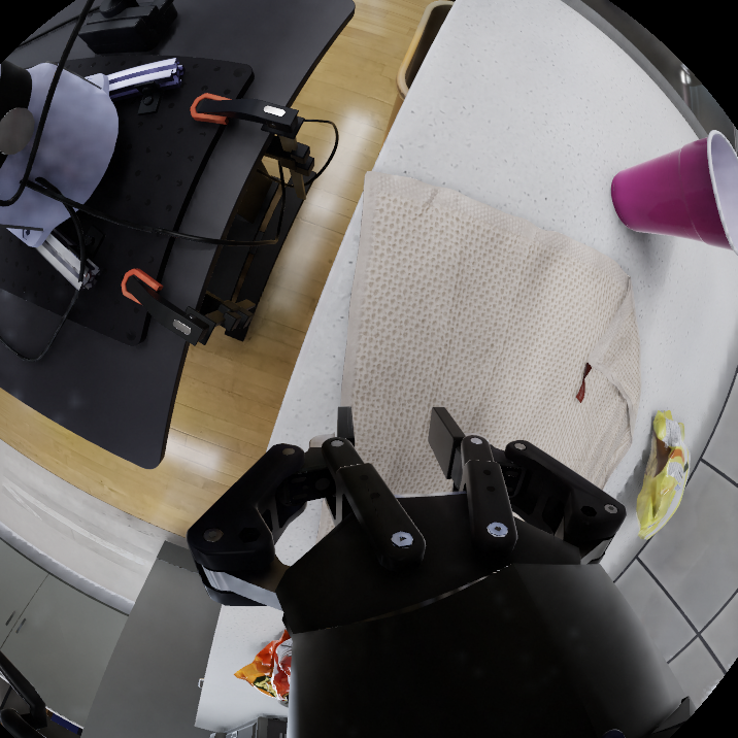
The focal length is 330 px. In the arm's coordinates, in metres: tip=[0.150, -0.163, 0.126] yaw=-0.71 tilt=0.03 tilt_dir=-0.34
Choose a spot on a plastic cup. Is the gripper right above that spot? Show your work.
Plastic cup: pixel (652, 204)
Spot straight below the gripper: (375, 386)
Error right in the image: about 0.210 m
Error up in the image: about 0.162 m
Image right, in the arm's axes = (cos(yaw), sin(yaw)) = (cos(-0.71), sin(-0.71)) = (0.758, -0.652)
Image up, in the arm's axes = (-sin(yaw), cos(yaw)) = (0.652, 0.758)
Move = error right * image right + error up * image up = 0.210 * (0.758, -0.652) + 0.162 * (0.652, 0.758) = (0.265, -0.014) m
Goal = tip + move = (0.150, -0.163) + (0.265, -0.014) = (0.415, -0.177) m
Length of the move = sqrt(0.265^2 + (-0.014)^2) = 0.265 m
Lined up (within 0.02 m)? 0.265 >= 0.02, so no
